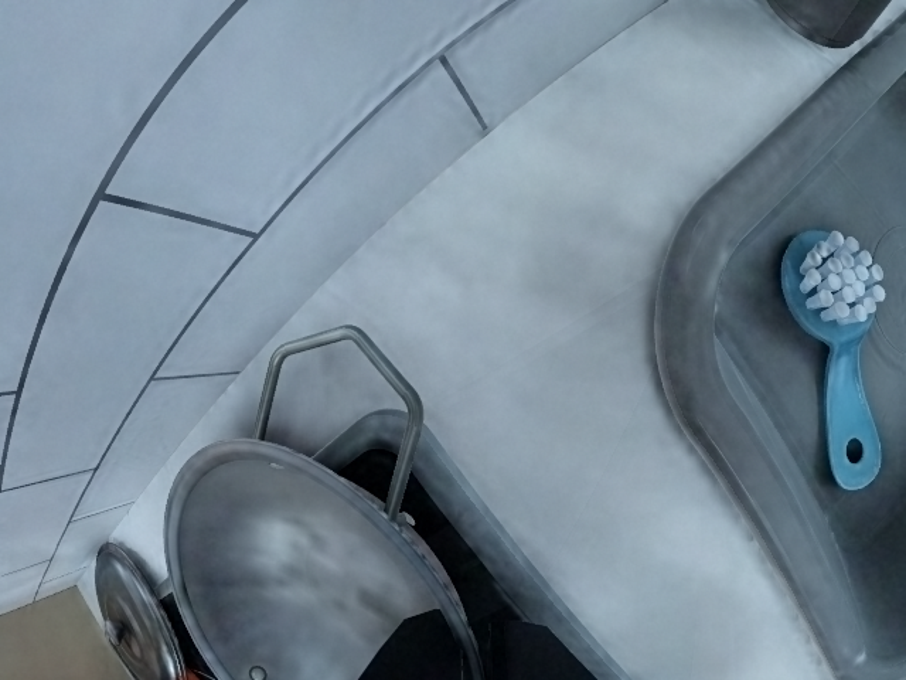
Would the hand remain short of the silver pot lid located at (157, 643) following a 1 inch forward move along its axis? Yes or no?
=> Yes
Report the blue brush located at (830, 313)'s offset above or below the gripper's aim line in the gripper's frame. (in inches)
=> 3.1 inches up
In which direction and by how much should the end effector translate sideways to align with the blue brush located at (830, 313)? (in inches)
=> 4.9 inches to the right
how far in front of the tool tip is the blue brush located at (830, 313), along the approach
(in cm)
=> About 2.8 centimeters
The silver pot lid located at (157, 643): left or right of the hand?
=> Left
